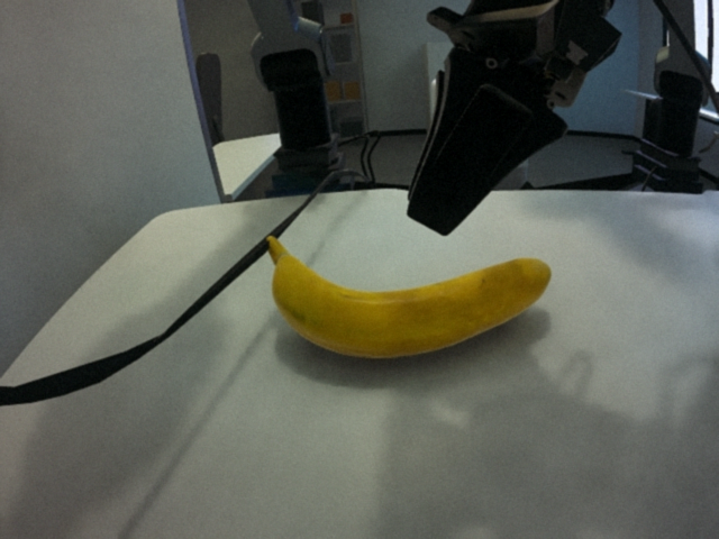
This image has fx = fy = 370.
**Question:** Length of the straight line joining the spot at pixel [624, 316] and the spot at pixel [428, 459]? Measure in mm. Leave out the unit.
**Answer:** 179

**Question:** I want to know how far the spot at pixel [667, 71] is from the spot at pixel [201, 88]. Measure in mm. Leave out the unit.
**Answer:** 1868

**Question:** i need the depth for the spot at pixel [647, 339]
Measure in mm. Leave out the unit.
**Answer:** 195

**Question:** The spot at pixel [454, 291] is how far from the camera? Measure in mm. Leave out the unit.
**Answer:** 203

